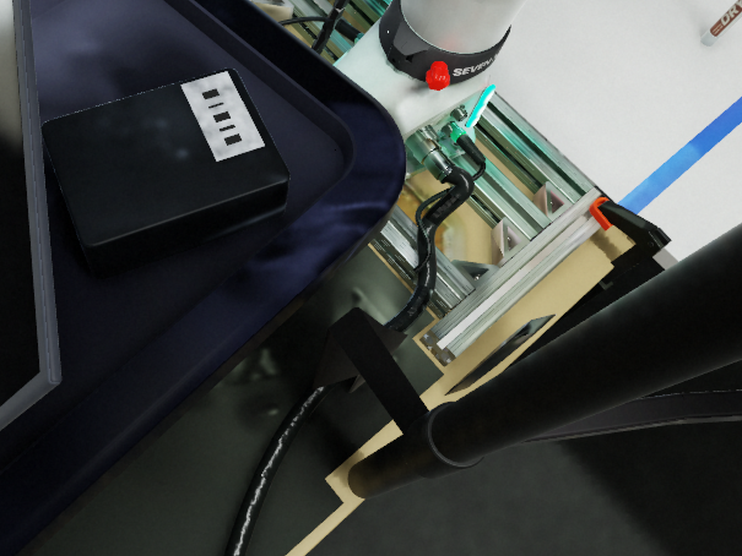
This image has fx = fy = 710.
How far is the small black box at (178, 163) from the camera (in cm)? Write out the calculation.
Physical span ≈ 15.4 cm
Edges: (66, 203), (269, 132)
Apparent span = √((269 − 66)² + (203 − 132)²) = 215 px
Distance from the camera = focal length × physical span / apparent span = 710 × 15.4 / 215 = 50.9 cm
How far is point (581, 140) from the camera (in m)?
0.841
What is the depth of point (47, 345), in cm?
29.9
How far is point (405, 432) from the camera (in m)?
0.491
